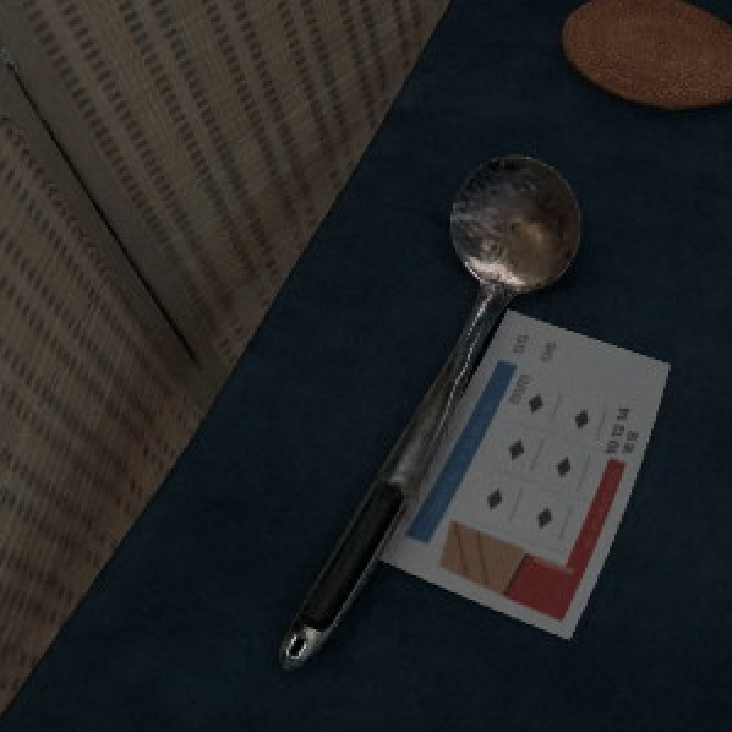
Estimate the distance between the camera and the spot at (99, 681). A rough figure will do.
Answer: 11 inches
What depth would a depth sensor at the camera report for the white printed card located at (512, 552)? A rough figure will do.
Answer: 11 inches
Measure the straight-line distance from the silver ladle located at (507, 192) to the white printed card located at (512, 552). A rough figure will do.
Answer: 7 inches
